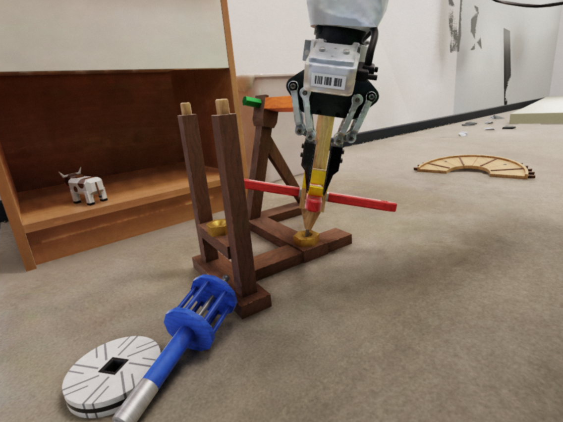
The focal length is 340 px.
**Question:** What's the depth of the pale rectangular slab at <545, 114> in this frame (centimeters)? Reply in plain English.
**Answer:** The photo places the pale rectangular slab at <545, 114> at a depth of 158.9cm.

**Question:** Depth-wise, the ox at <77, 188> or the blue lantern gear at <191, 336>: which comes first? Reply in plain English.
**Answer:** Of the ox at <77, 188> and the blue lantern gear at <191, 336>, the camera is closer to the blue lantern gear.

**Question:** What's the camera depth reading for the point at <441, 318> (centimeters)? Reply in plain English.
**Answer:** The distance from the camera to the point at <441, 318> is 33.1cm.

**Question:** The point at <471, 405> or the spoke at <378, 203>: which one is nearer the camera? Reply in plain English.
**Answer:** Weighing the point at <471, 405> against the spoke at <378, 203> for camera distance, the nearer is the point at <471, 405>.

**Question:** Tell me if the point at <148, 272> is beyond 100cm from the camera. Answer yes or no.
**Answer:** No

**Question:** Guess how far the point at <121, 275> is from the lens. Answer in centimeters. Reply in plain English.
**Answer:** The distance between the lens and the point at <121, 275> is 47.7cm.

